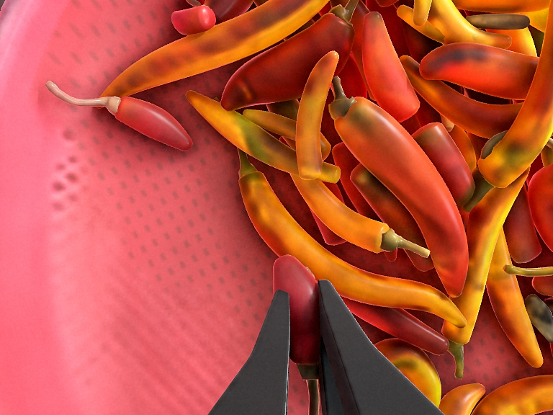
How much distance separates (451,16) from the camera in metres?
0.165

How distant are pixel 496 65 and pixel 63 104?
0.523 feet

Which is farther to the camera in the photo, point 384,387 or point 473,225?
point 473,225

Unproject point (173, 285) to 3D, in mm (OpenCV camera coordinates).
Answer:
(-43, 33, 193)

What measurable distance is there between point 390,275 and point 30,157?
14.8 cm

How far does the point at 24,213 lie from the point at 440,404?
0.584ft

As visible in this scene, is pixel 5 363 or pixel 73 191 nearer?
pixel 5 363

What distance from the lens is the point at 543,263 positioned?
0.639ft

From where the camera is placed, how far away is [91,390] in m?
0.183

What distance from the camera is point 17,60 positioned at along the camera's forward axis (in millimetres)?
156

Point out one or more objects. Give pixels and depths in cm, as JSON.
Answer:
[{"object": "orange chili", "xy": [231, 33], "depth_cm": 16.7}, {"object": "red chili", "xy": [467, 57], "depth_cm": 16.1}]

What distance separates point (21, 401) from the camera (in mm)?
160

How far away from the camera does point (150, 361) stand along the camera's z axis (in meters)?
0.192

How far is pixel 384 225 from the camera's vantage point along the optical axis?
0.163 m

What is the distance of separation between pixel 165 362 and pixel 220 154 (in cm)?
9.0

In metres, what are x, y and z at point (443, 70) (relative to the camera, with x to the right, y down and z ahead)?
(0.059, -0.048, 0.164)

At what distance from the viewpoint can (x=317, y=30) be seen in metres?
0.166

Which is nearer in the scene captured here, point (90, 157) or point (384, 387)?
point (384, 387)
